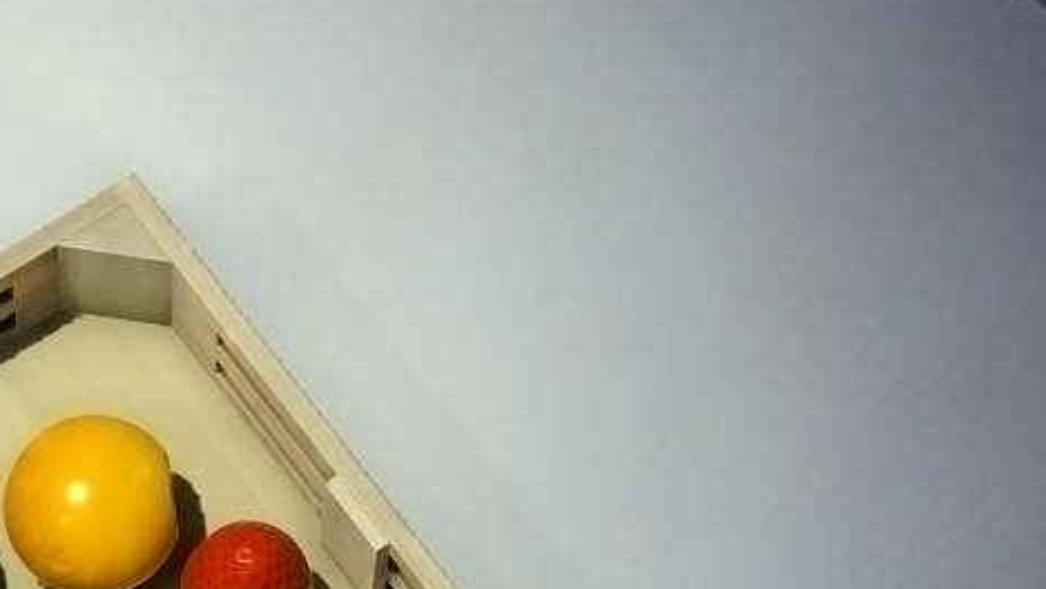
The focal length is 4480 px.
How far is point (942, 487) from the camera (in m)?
1.538
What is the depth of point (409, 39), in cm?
161.0
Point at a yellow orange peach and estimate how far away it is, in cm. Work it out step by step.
Location: (117, 538)
Opposite edges: (4, 516), (173, 496)
Span in pixels = √((173 - 4)² + (516 - 496)²) = 170 px
True span ≈ 5.7 cm
Distance from the camera = focal length · true span / span in pixels = 4480 · 5.7 / 170 = 150.2 cm
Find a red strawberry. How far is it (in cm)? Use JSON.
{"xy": [230, 567], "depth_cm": 146.8}
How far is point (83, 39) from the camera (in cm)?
160.9
